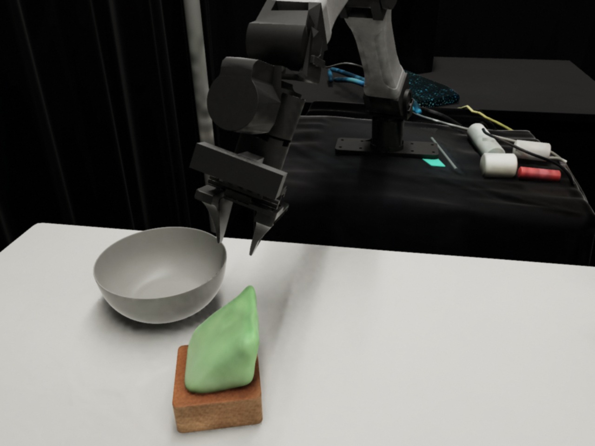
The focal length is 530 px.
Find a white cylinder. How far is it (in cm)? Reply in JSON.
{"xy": [491, 169], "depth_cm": 93.5}
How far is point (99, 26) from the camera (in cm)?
144.7
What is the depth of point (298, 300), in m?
0.727
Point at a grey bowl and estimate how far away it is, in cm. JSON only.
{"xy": [127, 276], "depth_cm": 74.5}
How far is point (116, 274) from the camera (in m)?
0.733
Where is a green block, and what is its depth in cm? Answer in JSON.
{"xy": [228, 359], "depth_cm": 51.5}
